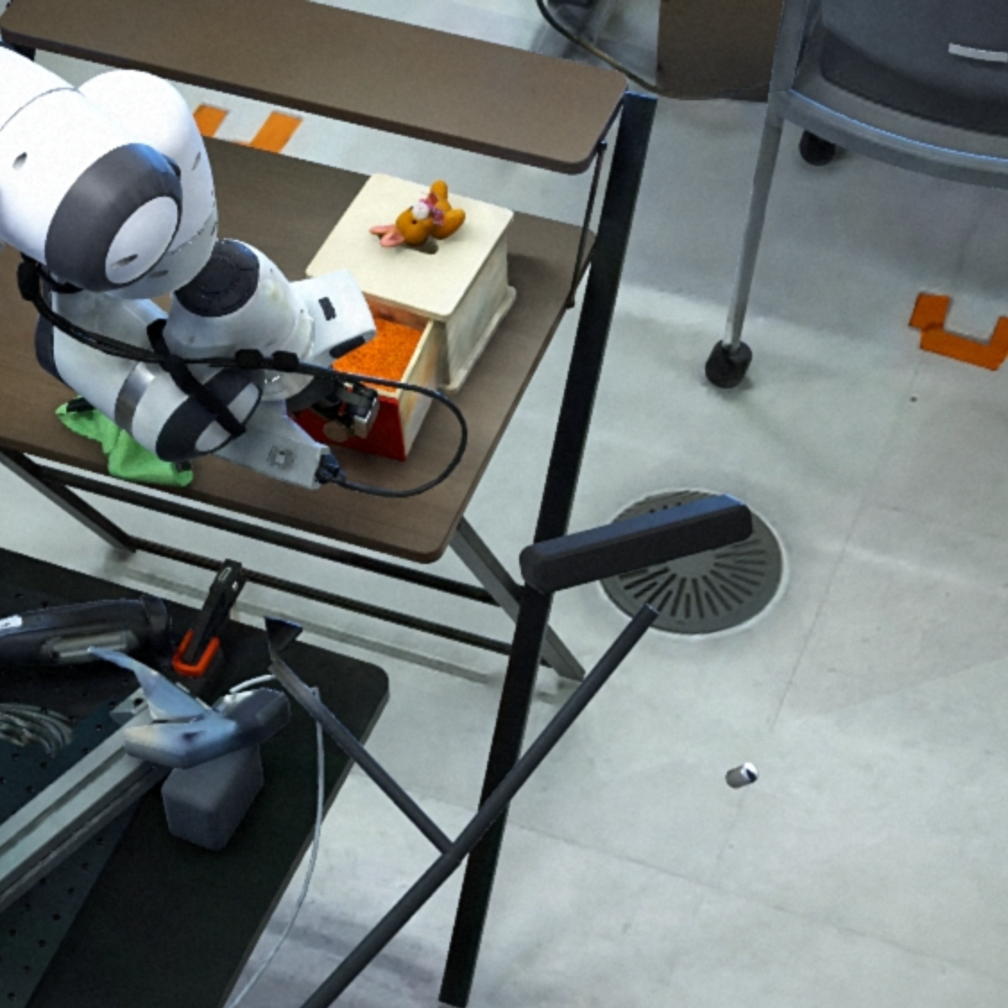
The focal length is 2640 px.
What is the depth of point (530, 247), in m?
2.63
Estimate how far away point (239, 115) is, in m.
3.82
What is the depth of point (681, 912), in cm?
294.3
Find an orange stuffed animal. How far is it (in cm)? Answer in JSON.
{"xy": [418, 226], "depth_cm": 244.9}
